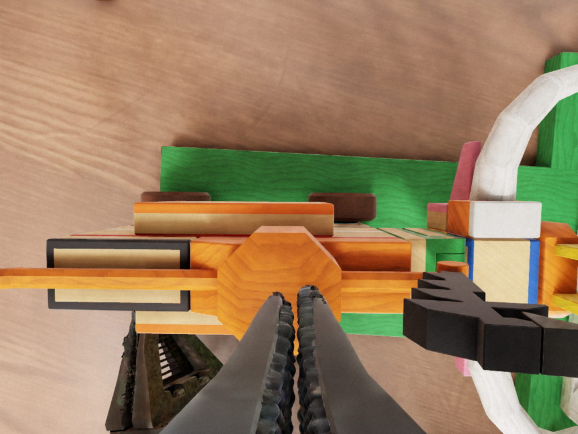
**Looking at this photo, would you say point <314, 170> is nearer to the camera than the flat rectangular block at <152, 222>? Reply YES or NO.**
NO

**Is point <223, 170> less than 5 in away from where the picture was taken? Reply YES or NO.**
NO

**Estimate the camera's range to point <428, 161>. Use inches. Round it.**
12 in

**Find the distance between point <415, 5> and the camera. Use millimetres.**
323 mm

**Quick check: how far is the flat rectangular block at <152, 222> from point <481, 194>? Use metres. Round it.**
0.16 m

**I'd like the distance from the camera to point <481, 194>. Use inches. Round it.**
7 in

